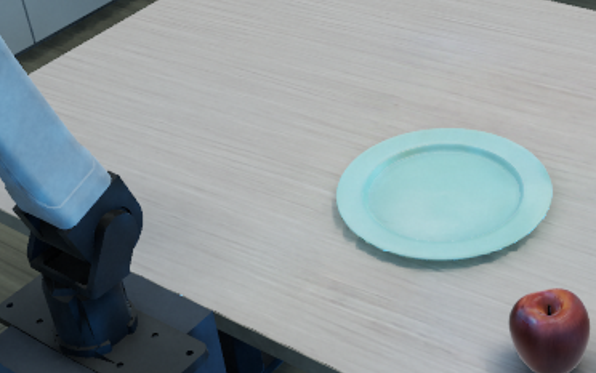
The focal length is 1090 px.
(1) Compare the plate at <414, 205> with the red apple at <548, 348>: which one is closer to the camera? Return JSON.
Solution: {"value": "red apple"}
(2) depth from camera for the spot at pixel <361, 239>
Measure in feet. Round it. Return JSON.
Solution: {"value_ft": 4}
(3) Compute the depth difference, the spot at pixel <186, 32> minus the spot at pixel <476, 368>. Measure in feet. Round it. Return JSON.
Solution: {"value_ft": 2}
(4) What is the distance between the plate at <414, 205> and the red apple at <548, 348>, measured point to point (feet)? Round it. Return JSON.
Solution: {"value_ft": 1}
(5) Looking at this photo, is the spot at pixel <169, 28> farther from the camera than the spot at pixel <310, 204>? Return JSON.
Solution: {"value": true}
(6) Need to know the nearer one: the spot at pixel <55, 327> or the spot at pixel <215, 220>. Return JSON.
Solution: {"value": "spot at pixel <55, 327>"}
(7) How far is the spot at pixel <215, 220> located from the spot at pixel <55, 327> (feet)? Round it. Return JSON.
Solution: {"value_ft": 1}
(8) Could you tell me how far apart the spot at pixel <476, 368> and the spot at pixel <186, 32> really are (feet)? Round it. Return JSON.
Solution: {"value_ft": 3}
